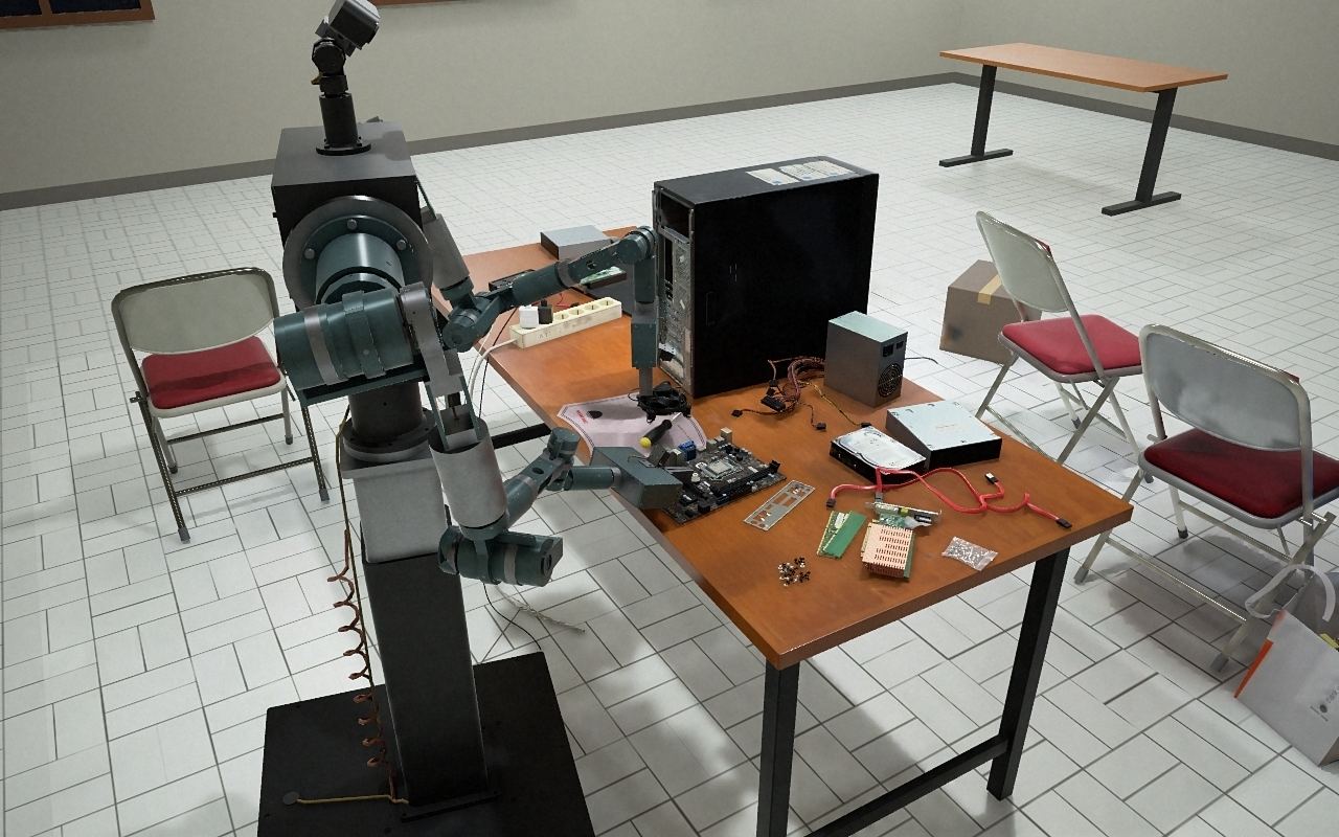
check: width of the silver power supply located at [875, 346] < 1.2 feet? Answer in JSON.
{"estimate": true}
Which is closer: the black cpu cooler located at [670, 400], the white shopping bag located at [1294, 642]? Answer in JSON.
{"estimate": "black cpu cooler"}
Please determine how far apart the black cpu cooler located at [670, 400] and the folding chair located at [1249, 440] are. Report lengths in feet. No need to be exact. Answer in JSON.
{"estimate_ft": 4}
Tell me how far into the scene the silver power supply located at [875, 346] sits, measured from the camera. Report lengths in feet. No need to be exact. Answer in JSON.
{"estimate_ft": 6}
